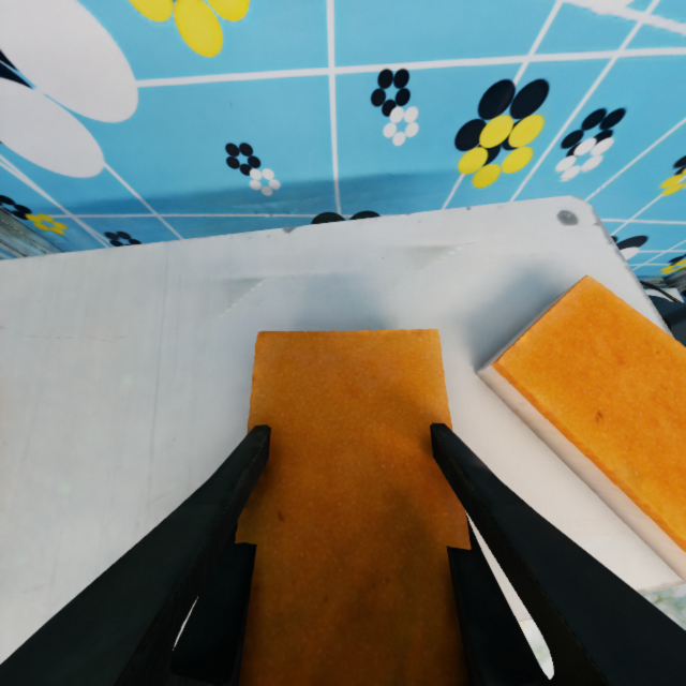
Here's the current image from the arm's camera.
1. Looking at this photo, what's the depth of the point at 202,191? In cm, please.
~33.4 centimeters
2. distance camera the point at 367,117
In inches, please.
~10.6 inches
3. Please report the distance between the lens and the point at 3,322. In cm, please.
~13.4 centimeters
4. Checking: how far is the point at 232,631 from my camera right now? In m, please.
~0.066 meters
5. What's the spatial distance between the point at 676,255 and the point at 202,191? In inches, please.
~34.2 inches
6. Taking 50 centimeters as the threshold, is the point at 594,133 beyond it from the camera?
Nope
